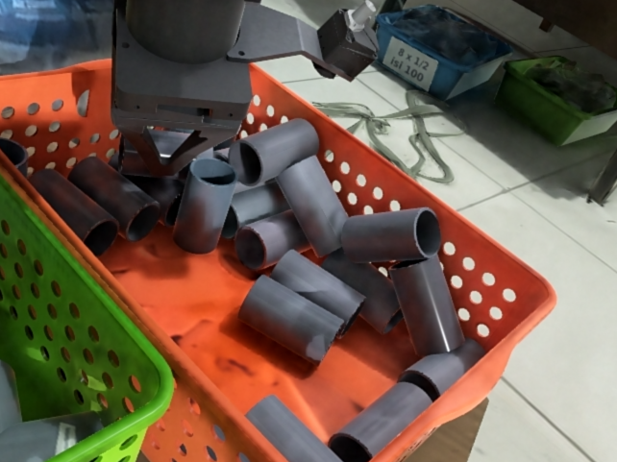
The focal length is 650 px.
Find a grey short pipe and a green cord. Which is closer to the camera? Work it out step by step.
Grey short pipe: at (395, 236), depth ≈ 38.4 cm
Green cord: at (408, 96), depth ≈ 132.2 cm
Depths: 38.4 < 132.2
Closer: grey short pipe
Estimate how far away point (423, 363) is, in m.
0.374
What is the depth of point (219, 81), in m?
0.319
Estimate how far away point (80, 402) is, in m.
0.299
